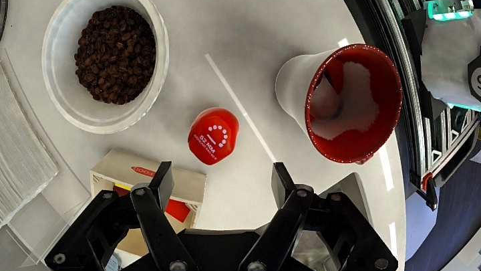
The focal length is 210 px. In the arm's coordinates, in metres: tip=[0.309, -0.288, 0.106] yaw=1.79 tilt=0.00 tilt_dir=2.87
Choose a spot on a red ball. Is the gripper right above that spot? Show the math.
Red ball: at (210, 128)
Where the gripper would land: (222, 144)
Offset right in the image ≈ -0.011 m
Offset up in the image ≈ 0.017 m
Image right, in the arm's axes = (cos(yaw), sin(yaw)) = (cos(1.79), sin(1.79)) = (-0.217, 0.976)
Image up, in the arm's axes = (-sin(yaw), cos(yaw)) = (-0.976, -0.217)
Move = offset right × image right + offset up × image up = -0.011 × (-0.217, 0.976) + 0.017 × (-0.976, -0.217) = (-0.014, -0.014) m
Goal = tip + move = (0.309, -0.288) + (-0.014, -0.014) = (0.295, -0.302) m
Length of the move = √((-0.014)² + (-0.014)²) = 0.01980 m
Lined up (within 0.02 m)? 0.01980 < 0.02, so yes
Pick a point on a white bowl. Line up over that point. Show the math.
White bowl: at (66, 32)
Where the gripper would land: (222, 144)
Offset right in the image ≈ -0.176 m
Offset up in the image ≈ 0.125 m
Image right, in the arm's axes = (cos(yaw), sin(yaw)) = (cos(1.79), sin(1.79)) = (-0.217, 0.976)
Image up, in the arm's axes = (-sin(yaw), cos(yaw)) = (-0.976, -0.217)
Move = offset right × image right + offset up × image up = -0.176 × (-0.217, 0.976) + 0.125 × (-0.976, -0.217) = (-0.084, -0.199) m
Goal = tip + move = (0.309, -0.288) + (-0.084, -0.199) = (0.225, -0.487) m
Length of the move = √((-0.084)² + (-0.199)²) = 0.216 m
Already lined up (within 0.02 m)? 0.216 ≥ 0.02, so no
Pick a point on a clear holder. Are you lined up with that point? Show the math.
Clear holder: at (52, 211)
Where the gripper would land: (222, 144)
Offset right in the image ≈ -0.226 m
Offset up in the image ≈ -0.092 m
Image right, in the arm's axes = (cos(yaw), sin(yaw)) = (cos(1.79), sin(1.79)) = (-0.217, 0.976)
Image up, in the arm's axes = (-sin(yaw), cos(yaw)) = (-0.976, -0.217)
Move = offset right × image right + offset up × image up = -0.226 × (-0.217, 0.976) + (-0.092) × (-0.976, -0.217) = (0.139, -0.201) m
Goal = tip + move = (0.309, -0.288) + (0.139, -0.201) = (0.448, -0.489) m
Length of the move = √(0.139² + (-0.201)²) = 0.244 m
Lined up (within 0.02 m)? 0.244 ≥ 0.02, so no
